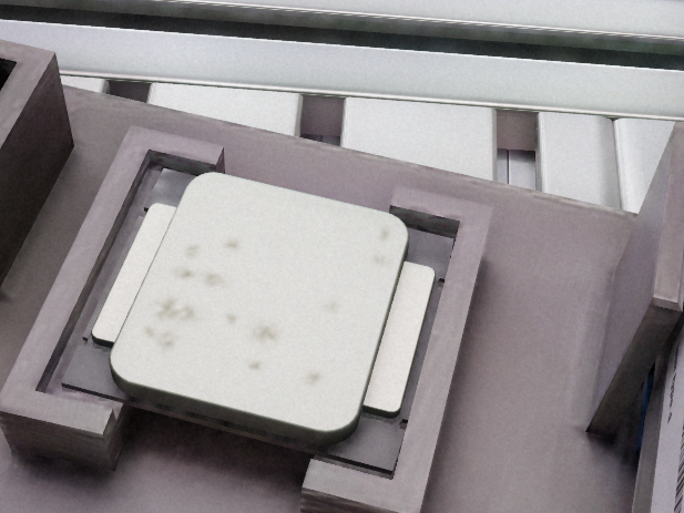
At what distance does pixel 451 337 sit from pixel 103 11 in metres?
0.122

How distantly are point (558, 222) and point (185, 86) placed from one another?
0.081m

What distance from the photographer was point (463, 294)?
0.620 ft

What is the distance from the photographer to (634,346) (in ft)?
0.550

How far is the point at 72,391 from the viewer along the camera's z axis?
181 mm

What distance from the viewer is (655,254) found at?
16.4 cm

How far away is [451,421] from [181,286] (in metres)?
0.049

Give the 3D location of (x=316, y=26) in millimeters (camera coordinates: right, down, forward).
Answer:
(-6, -51, 258)

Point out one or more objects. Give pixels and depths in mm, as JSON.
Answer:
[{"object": "silver cpu chip", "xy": [350, 305], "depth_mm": 185}]

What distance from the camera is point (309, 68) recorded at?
24.5 cm

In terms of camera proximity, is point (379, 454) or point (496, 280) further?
point (496, 280)

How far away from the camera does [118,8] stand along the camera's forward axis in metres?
0.258

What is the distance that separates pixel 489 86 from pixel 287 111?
4.3 centimetres

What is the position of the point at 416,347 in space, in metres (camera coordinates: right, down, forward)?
(0.012, 0.014, 0.184)

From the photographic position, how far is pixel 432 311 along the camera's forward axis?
0.190m

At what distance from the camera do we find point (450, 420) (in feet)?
0.625

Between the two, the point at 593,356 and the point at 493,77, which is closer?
the point at 593,356

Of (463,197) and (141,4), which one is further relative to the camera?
(141,4)
